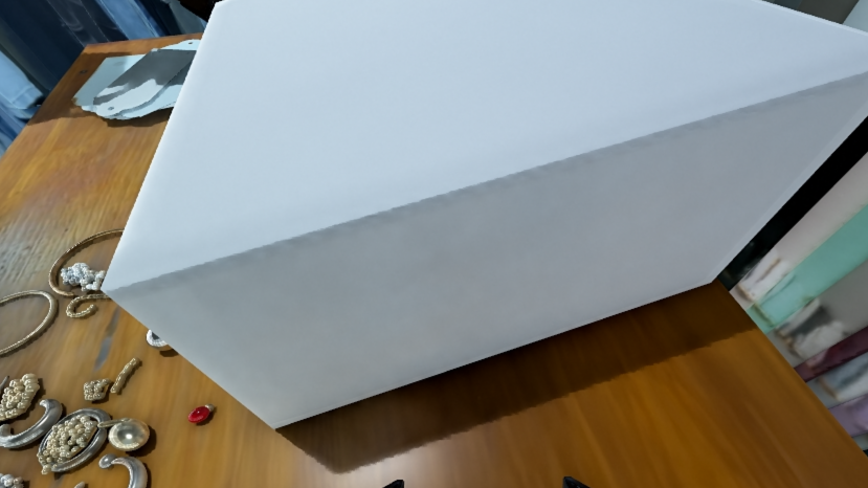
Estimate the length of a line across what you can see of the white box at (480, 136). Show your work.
True size ≈ 27.2 cm
Endpoints: (111, 261), (828, 20)
Size in pixels = √((828 - 111)² + (261 - 20)²) = 756 px
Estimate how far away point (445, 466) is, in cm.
18.6
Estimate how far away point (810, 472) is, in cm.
18.5
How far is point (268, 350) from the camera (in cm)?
14.0
